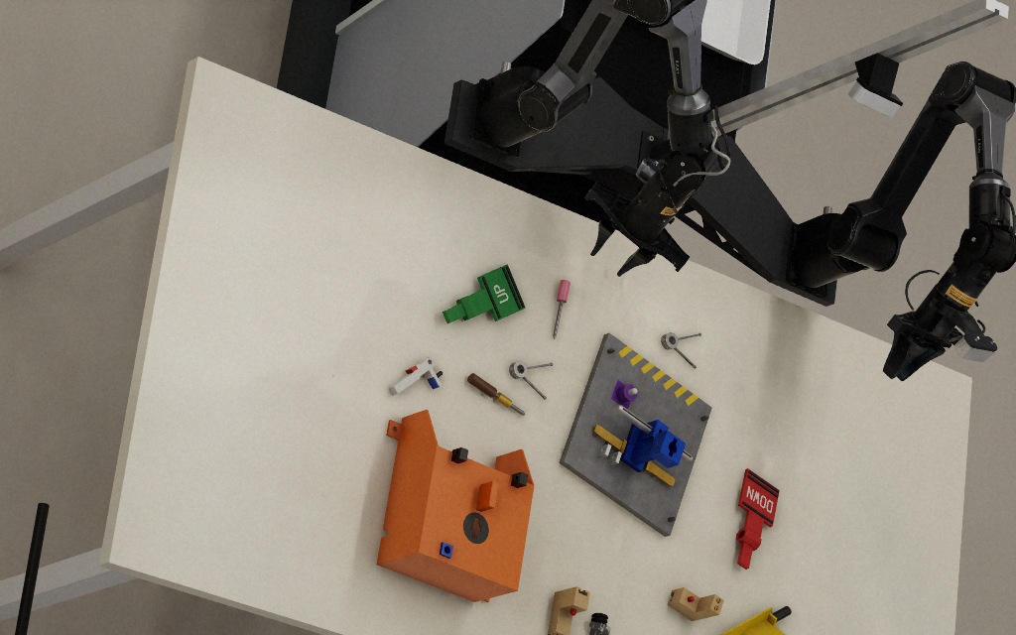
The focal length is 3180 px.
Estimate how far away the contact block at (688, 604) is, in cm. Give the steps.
True span ~ 7.5 cm
Endpoints: (669, 600), (720, 611)
Span in the image = sqrt((720 - 669)**2 + (611 - 600)**2) = 52 px
Distance = focal length * true span / span in the image = 3180 * 7.5 / 52 = 458.7 cm
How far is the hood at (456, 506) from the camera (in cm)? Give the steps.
True span ~ 18.9 cm
Endpoints: (388, 496), (528, 518)
Span in the image = sqrt((528 - 388)**2 + (518 - 496)**2) = 142 px
Distance = focal length * true span / span in the image = 3180 * 18.9 / 142 = 423.3 cm
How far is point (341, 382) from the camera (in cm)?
420.1
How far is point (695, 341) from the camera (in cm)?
460.6
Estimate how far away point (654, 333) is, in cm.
456.1
